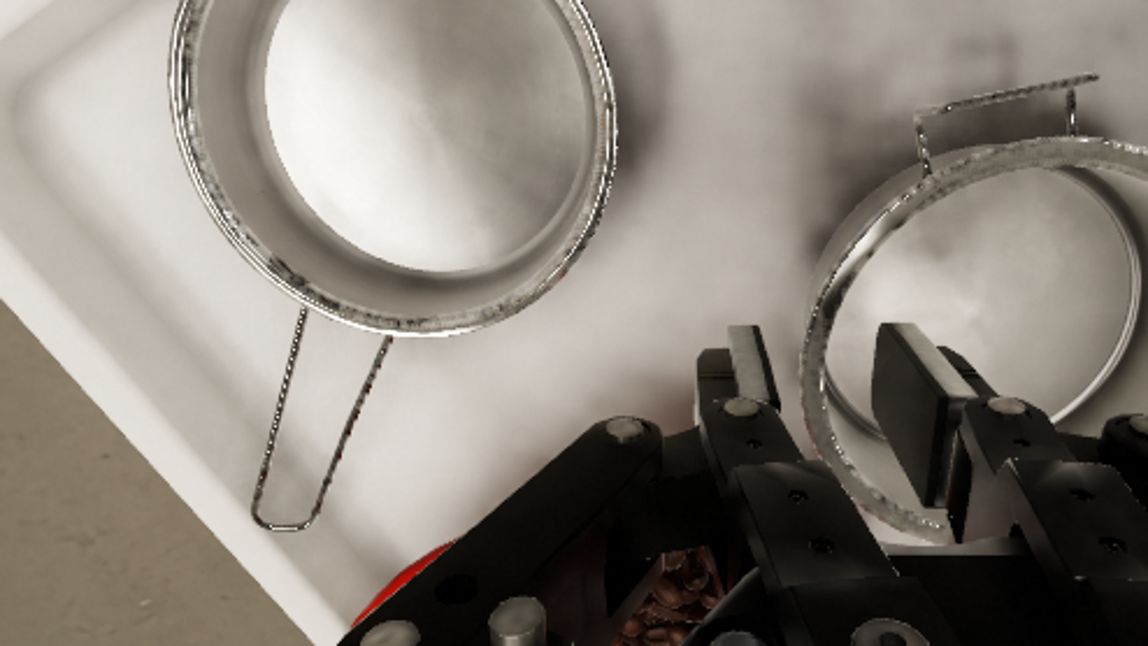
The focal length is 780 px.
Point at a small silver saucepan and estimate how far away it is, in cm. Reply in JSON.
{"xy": [349, 42], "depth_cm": 18.6}
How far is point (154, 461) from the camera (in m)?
0.204
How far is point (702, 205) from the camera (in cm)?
19.8
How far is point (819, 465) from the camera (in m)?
0.097
